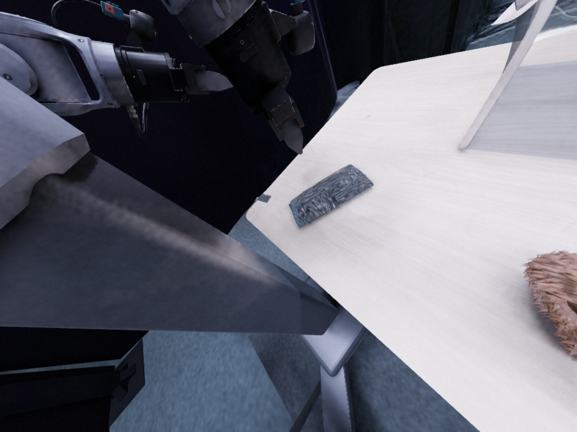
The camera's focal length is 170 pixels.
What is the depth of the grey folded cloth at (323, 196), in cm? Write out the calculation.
Actual size ≈ 15.6 cm
Edge pixels: (293, 215), (363, 173)
Size in the image = sqrt((363 - 293)^2 + (215 - 173)^2) = 82 px
Depth = focal length * actual size / size in the image = 170 * 15.6 / 82 = 32.3 cm
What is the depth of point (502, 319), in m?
0.17
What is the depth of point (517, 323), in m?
0.16
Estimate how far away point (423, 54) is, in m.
1.23
